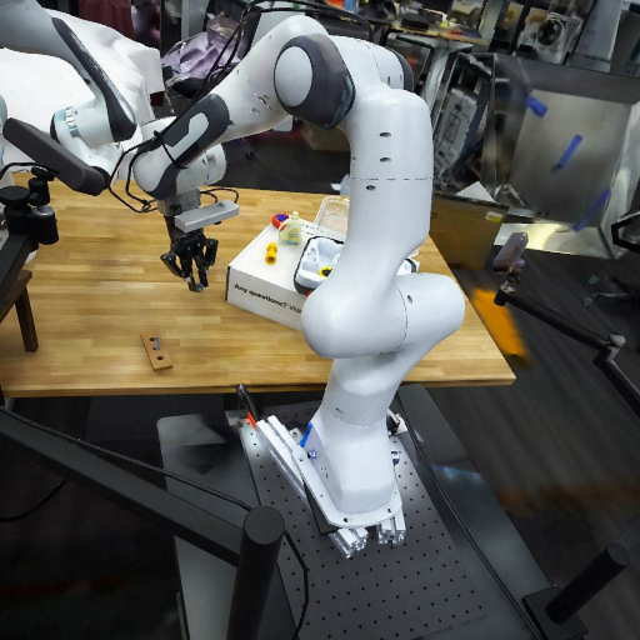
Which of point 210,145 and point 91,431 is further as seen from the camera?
point 91,431

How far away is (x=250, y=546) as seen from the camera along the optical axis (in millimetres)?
438

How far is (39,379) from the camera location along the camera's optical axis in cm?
107.8

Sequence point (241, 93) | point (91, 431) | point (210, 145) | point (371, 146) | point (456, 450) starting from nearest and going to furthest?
point (371, 146) < point (241, 93) < point (210, 145) < point (456, 450) < point (91, 431)

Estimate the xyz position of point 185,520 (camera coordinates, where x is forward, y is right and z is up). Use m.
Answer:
(0.481, -0.121, -0.180)

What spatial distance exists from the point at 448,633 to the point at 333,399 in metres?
0.405

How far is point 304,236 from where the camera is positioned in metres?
1.456

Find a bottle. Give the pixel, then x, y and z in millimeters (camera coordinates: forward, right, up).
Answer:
[293,235], at (1386, -70, 219)

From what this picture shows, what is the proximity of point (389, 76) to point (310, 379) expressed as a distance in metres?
0.686

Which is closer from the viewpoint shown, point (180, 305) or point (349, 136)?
point (349, 136)

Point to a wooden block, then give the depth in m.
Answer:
(160, 353), 1.163 m

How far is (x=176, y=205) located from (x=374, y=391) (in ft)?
1.840

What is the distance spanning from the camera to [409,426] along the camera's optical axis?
3.018 ft

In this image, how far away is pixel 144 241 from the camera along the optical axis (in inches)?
59.09

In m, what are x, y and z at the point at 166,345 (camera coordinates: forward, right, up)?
(1.212, -0.347, -0.058)

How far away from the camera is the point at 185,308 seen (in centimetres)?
132.0

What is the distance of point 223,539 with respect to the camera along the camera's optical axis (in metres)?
0.474

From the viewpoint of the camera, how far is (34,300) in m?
1.246

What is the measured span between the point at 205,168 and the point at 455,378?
75.5cm
